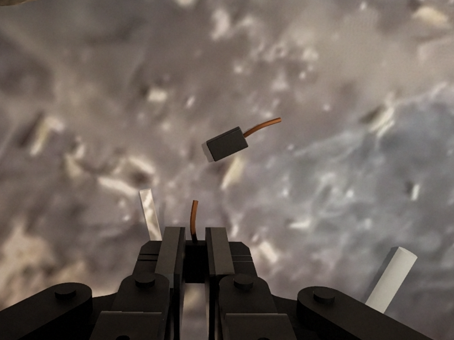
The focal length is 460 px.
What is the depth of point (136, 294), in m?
0.108
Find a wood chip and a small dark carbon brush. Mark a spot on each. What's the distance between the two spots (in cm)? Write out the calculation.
Wood chip: at (145, 196), depth ≈ 18.1 cm
Small dark carbon brush: at (237, 139), depth ≈ 17.3 cm
Difference across the image ≈ 4.2 cm
Depth difference = 18.1 - 17.3 = 0.8 cm
Straight-line distance = sqrt(difference across the image^2 + depth difference^2) = sqrt(4.2^2 + 0.8^2) = 4.3 cm
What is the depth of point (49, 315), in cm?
9.9
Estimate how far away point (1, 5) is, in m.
0.146
